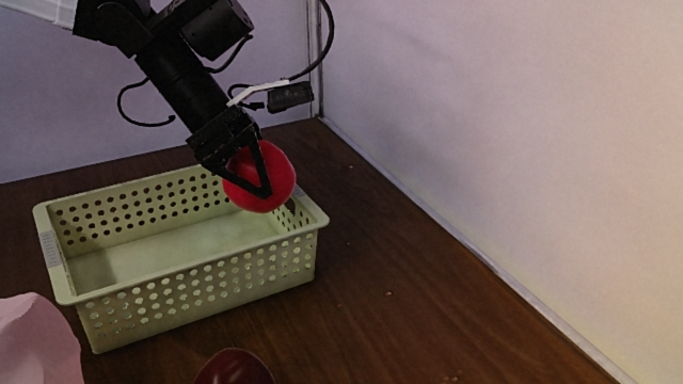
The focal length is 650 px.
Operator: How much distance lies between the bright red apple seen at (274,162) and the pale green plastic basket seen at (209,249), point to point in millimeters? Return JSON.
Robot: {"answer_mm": 190}
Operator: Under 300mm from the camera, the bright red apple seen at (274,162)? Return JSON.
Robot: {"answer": false}
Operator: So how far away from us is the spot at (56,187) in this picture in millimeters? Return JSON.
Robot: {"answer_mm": 982}
